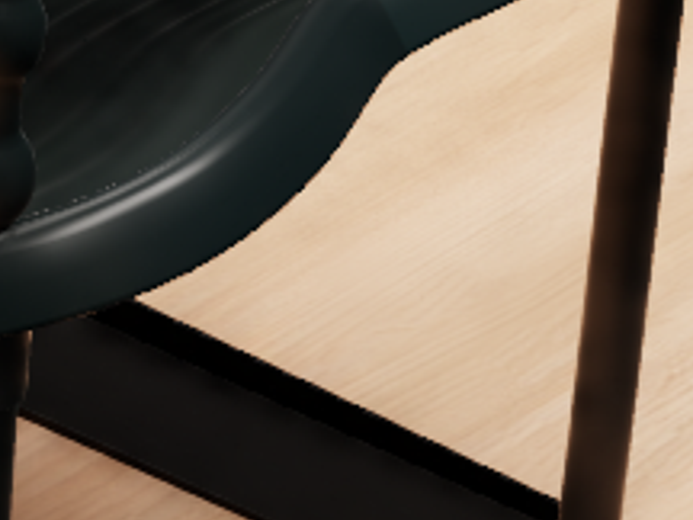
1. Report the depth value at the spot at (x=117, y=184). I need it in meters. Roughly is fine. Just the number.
1.2
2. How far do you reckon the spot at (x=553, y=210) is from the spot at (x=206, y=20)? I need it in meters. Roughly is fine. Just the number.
0.3
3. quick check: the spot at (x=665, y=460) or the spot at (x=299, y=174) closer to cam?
spot at (x=299, y=174)
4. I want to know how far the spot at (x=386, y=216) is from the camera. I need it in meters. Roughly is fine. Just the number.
1.6
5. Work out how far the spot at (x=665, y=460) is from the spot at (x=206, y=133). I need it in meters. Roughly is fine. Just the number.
0.3
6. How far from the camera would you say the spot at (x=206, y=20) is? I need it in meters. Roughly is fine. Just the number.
1.3
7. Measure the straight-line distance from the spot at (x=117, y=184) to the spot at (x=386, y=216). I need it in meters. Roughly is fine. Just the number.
0.4
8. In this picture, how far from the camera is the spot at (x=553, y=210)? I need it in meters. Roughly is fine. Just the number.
1.6
